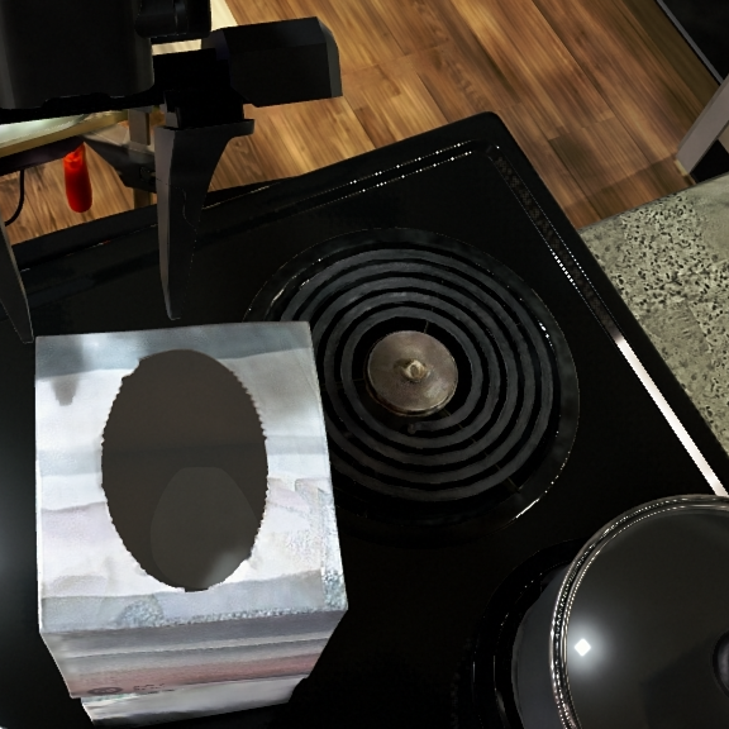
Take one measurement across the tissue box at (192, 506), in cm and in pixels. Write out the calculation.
Actual size ≈ 11.1 cm
Edge pixels: (36, 518), (333, 497)
Size in the image = √((333 - 36)² + (518 - 497)²) = 298 px
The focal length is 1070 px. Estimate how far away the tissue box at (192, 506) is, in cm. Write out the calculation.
Depth = focal length × actual size / size in the image = 1070 × 11.1 / 298 = 39.9 cm
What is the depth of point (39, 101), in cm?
30.3
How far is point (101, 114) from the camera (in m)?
0.913
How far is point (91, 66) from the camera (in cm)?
30.0
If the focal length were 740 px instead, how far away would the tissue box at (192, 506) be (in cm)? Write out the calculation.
Depth = focal length × actual size / size in the image = 740 × 11.1 / 298 = 27.6 cm
